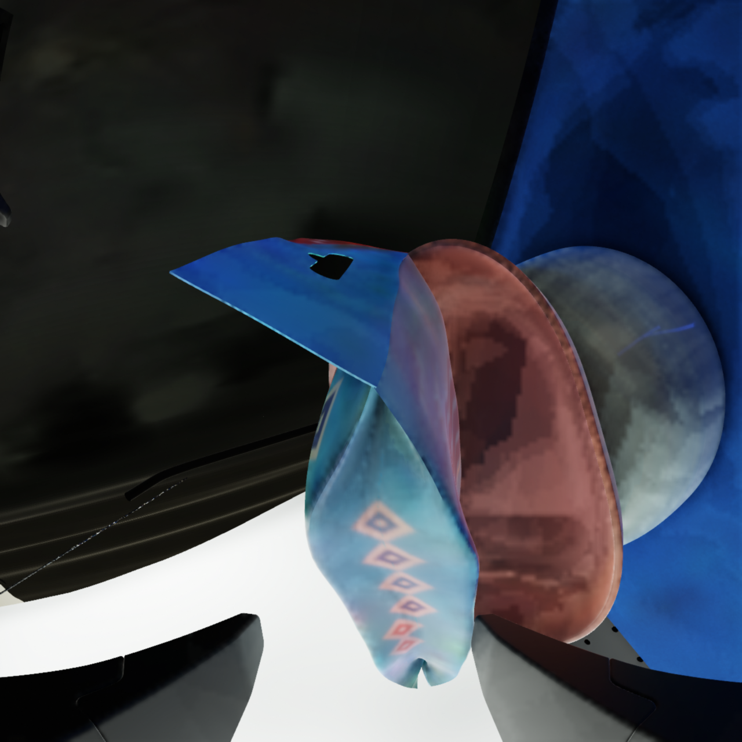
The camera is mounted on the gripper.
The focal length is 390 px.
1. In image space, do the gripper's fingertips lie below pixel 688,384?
Yes
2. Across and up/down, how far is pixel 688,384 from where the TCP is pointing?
Right 10.7 cm, up 5.3 cm
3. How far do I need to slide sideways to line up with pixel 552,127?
Right 8.8 cm
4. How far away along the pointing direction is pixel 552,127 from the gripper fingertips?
8.0 cm
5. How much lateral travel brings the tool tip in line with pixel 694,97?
Right 12.7 cm
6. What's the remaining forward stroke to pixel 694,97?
1.9 cm
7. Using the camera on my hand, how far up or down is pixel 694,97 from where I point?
Up 16.4 cm
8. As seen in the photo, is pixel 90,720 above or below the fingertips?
Below
